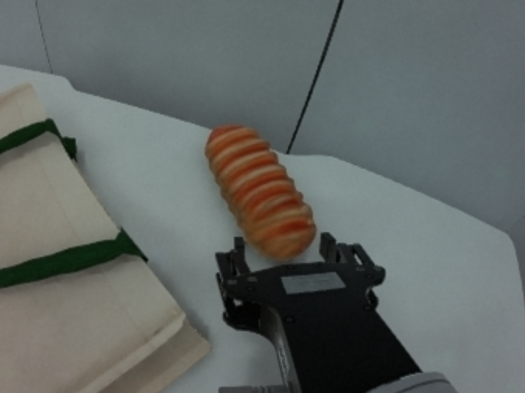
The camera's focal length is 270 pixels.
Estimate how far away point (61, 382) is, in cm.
10.0
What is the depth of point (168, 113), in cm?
36.5
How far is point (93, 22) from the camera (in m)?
0.286
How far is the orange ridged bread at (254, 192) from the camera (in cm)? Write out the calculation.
Actual size ~ 6.3 cm
Edges: (227, 210), (286, 173)
Size in the image = sqrt((286 - 227)**2 + (210 - 173)**2) = 70 px
Depth = focal length * actual size / size in the image = 270 * 6.3 / 70 = 24.3 cm
